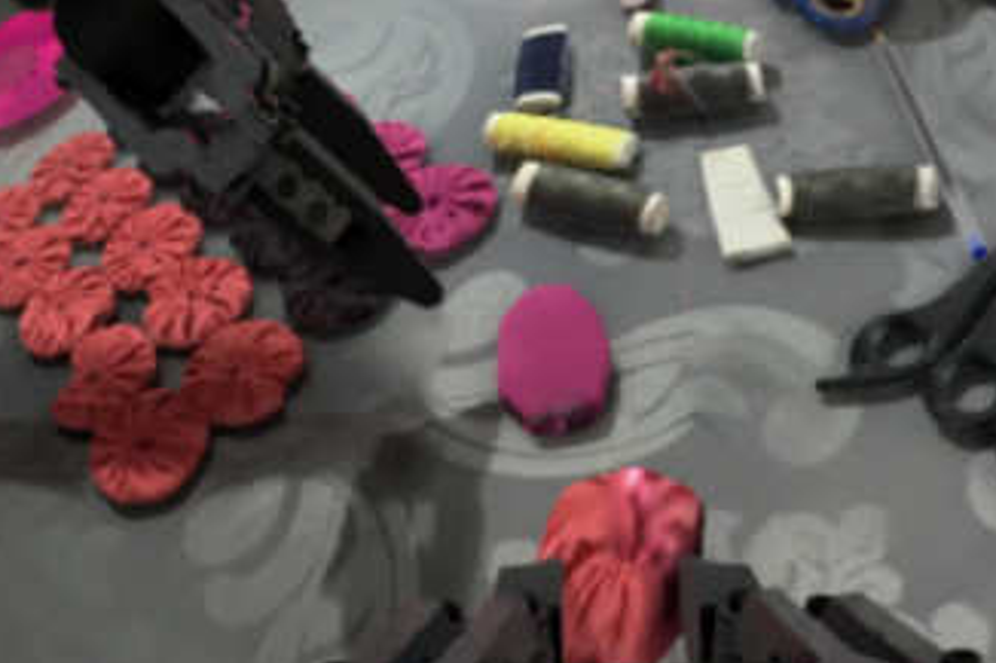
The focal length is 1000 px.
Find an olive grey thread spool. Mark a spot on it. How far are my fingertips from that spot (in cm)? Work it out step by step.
Where the fingertips would meet: at (617, 560), depth ≈ 22.8 cm
Olive grey thread spool: at (911, 181), depth ≈ 35.0 cm
Ahead = object depth - fingertip depth = 35.0 - 22.8 = 12.2 cm
Right of the fingertips ≈ 11.4 cm
Down from the fingertips ≈ -10.3 cm
Straight-line distance = √(ahead² + right² + down²) = √(12.2² + 11.4² + (-10.3)²) = 19.6 cm
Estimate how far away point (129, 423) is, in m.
0.345
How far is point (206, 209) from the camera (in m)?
0.418
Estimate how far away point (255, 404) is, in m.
0.342
